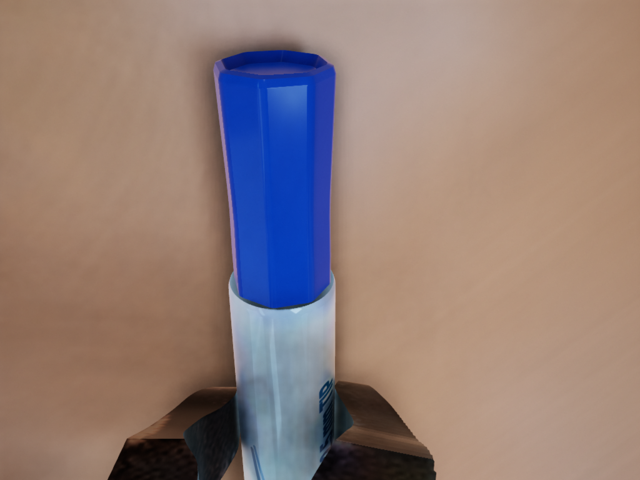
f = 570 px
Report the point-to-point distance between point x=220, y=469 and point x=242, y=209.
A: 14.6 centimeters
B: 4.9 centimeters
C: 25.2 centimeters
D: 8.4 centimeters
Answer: B: 4.9 centimeters
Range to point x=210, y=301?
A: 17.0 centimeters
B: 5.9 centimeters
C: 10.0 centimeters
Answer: C: 10.0 centimeters
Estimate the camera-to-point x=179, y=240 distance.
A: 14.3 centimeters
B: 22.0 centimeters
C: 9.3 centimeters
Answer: C: 9.3 centimeters
